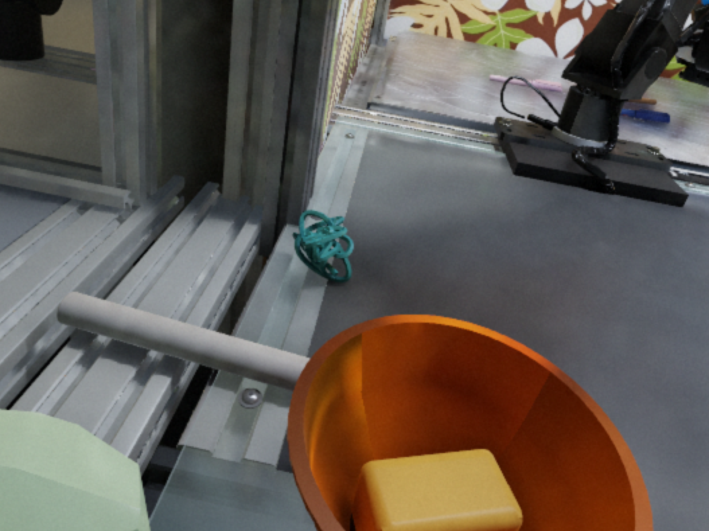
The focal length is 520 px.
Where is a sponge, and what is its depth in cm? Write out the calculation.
Position in the image: (413, 530)
Edge pixels: (355, 525), (515, 499)
Size in pixels = √((515 - 355)² + (525 - 499)²) = 162 px
Physical size ≈ 5.9 cm
Distance = focal length × physical size / size in pixels = 520 × 5.9 / 162 = 18.9 cm
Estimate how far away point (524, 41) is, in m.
1.344
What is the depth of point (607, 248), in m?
0.447
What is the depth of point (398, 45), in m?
1.158
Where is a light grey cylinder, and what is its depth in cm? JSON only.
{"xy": [260, 363], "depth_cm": 25.2}
